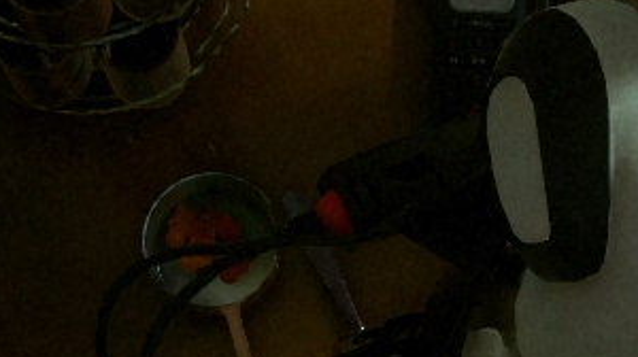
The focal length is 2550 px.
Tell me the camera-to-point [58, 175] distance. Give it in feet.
4.4 ft

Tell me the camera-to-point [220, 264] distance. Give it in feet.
3.6 ft

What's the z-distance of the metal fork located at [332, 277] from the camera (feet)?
4.3 ft

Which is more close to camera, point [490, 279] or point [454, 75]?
point [490, 279]

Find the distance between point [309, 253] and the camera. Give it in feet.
4.4 ft

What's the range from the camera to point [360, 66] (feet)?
4.5 ft

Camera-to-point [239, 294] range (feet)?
4.4 ft

